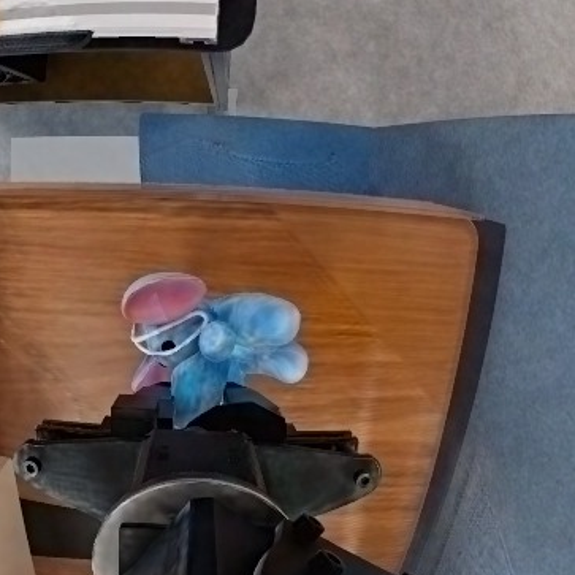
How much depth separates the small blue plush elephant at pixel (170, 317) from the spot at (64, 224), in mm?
53 millimetres.
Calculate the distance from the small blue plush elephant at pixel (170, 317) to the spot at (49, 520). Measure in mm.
200 millimetres.
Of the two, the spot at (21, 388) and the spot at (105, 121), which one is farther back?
The spot at (105, 121).
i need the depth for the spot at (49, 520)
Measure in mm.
260 millimetres.
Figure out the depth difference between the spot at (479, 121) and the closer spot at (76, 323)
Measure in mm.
38 millimetres.
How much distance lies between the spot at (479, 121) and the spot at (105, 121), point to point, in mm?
728 millimetres.
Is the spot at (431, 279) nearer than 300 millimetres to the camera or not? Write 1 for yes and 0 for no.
1
